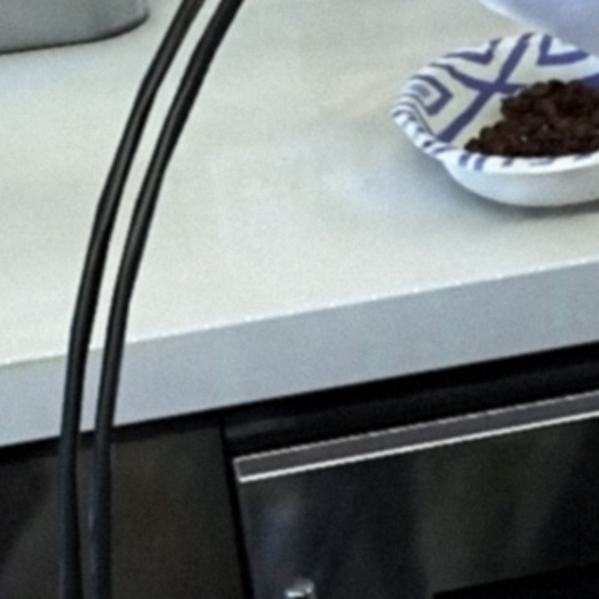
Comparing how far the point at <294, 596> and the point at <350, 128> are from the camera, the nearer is the point at <294, 596>.
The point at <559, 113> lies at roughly 1.34 metres from the camera.
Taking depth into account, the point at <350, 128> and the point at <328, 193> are 0.07 metres apart.
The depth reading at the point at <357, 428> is 1.23 metres.
